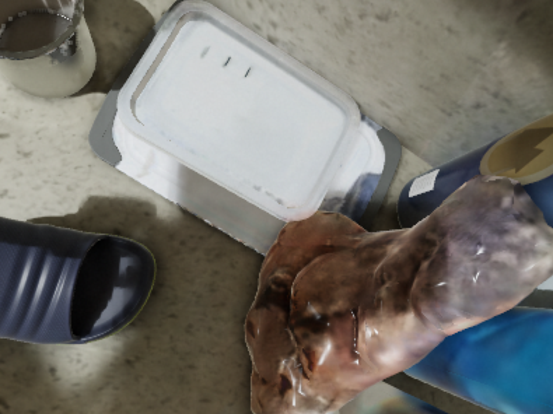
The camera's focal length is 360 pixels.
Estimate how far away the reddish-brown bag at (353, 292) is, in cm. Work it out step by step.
Actual span ≈ 26.5 cm
Opposite edges: (250, 353), (525, 191)
Apparent span = √((525 − 250)² + (353 − 191)²) = 319 px
Depth = focal length × actual span ÷ apparent span = 360 × 26.5 ÷ 319 = 29.9 cm
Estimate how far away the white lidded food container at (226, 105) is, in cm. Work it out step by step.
Actual span ≈ 22.8 cm
Opposite edges: (145, 53), (335, 173)
Apparent span = √((335 − 145)² + (173 − 53)²) = 225 px
Depth = focal length × actual span ÷ apparent span = 360 × 22.8 ÷ 225 = 36.5 cm
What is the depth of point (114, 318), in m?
0.335
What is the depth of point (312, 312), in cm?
33.0
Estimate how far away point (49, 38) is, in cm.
35.6
